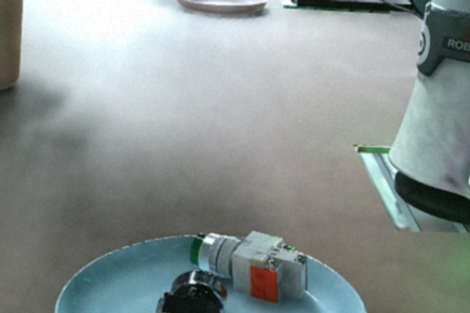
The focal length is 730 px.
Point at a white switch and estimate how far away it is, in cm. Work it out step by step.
Position in the image: (272, 275)
Opposite edges: (191, 246), (307, 279)
Size in the image = sqrt((307 - 191)**2 + (279 - 246)**2) = 121 px
True size ~ 8.1 cm
Depth = focal length * true size / size in the image = 730 * 8.1 / 121 = 48.9 cm
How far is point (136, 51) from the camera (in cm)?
109.5
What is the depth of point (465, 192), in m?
0.605
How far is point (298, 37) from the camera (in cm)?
125.5
